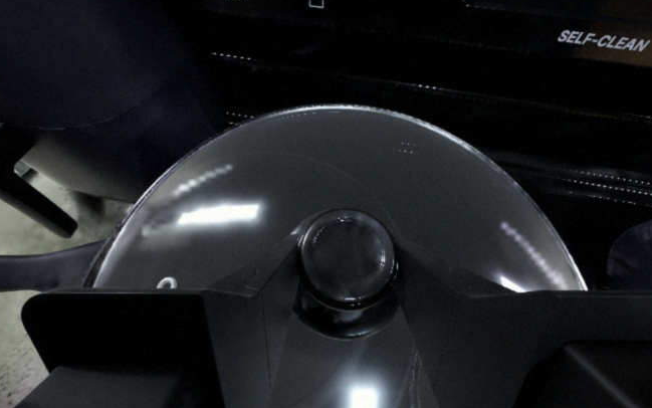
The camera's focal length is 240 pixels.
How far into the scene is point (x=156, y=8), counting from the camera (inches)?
9.0 inches
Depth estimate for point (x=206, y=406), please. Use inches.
1.7 inches
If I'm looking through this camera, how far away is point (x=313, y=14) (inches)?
8.5 inches
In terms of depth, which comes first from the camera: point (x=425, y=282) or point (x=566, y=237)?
point (x=425, y=282)
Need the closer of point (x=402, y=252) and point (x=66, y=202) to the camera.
point (x=402, y=252)
